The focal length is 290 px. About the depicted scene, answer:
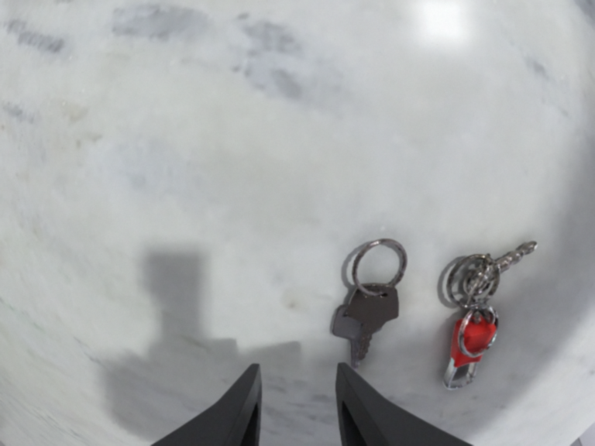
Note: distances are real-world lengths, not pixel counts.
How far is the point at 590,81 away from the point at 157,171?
0.236 m

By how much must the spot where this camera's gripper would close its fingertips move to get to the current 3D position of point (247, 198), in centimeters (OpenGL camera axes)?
(-2.1, 6.8, -2.1)

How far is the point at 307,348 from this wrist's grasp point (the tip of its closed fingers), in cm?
4.3

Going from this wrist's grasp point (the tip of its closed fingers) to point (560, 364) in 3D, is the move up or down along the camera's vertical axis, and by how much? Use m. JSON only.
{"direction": "down", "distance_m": 0.055}

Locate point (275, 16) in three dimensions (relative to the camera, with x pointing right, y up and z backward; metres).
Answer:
(-0.009, 0.084, -0.096)

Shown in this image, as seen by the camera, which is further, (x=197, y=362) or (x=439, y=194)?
(x=197, y=362)

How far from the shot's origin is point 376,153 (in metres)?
0.111

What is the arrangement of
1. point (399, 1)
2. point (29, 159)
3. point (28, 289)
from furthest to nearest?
point (28, 289) > point (29, 159) > point (399, 1)

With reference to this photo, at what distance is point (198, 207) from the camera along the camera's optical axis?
12.2 centimetres

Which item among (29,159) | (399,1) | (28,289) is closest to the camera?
(399,1)

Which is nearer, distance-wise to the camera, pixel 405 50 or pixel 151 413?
pixel 405 50

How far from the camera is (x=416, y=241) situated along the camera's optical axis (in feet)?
0.395

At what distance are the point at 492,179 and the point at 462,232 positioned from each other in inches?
1.13

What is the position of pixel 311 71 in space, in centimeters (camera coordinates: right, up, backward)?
(0.5, 5.9, -10.3)

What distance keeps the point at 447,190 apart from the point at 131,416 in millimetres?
279

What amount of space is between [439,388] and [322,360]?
0.083 metres

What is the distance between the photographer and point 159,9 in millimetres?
96

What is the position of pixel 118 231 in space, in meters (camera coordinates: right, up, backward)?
(-0.090, -0.005, -0.128)

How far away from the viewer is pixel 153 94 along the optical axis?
10.8cm

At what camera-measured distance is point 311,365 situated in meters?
0.144

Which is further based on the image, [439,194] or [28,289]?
[28,289]

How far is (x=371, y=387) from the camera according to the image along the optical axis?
7.3cm

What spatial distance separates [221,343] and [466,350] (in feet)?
0.416

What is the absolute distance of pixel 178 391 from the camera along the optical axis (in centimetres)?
15.9

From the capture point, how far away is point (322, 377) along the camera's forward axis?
146mm

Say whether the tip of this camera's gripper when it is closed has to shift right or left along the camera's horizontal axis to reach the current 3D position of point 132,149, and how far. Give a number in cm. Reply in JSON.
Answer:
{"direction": "left", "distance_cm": 7.6}

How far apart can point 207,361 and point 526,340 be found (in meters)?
0.200
